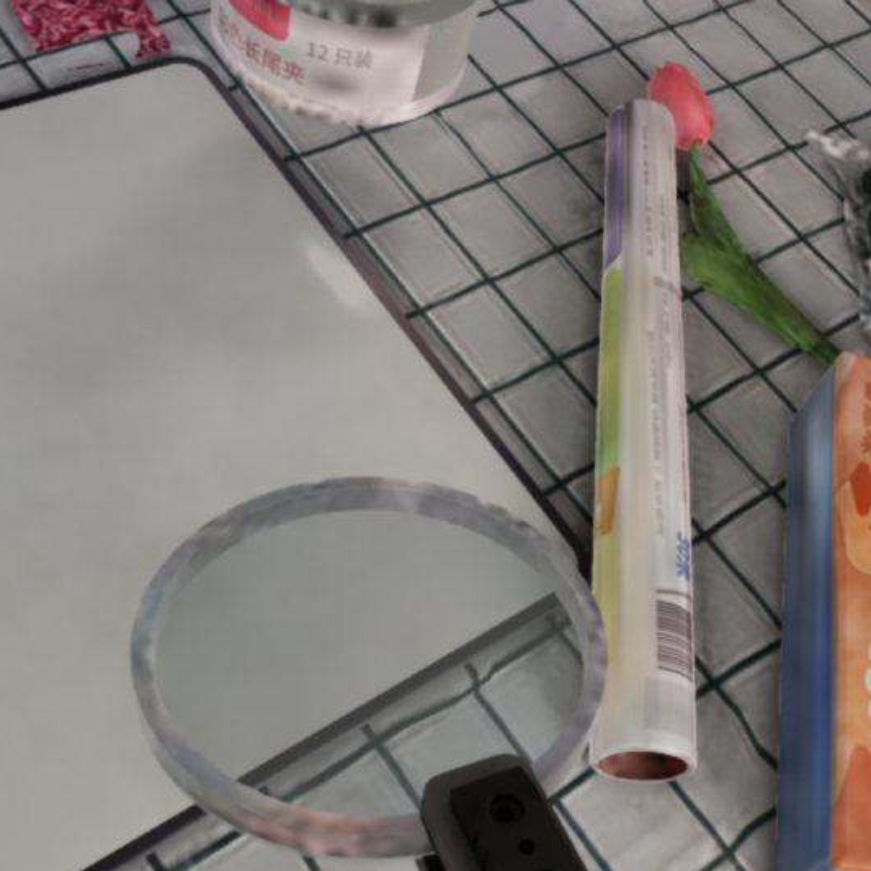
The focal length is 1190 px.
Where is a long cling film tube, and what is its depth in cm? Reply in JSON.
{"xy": [651, 701], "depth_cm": 38.1}
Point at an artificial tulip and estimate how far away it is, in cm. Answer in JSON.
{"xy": [680, 90], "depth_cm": 55.5}
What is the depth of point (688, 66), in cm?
60.9
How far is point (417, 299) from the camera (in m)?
0.490
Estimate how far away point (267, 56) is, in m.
0.409
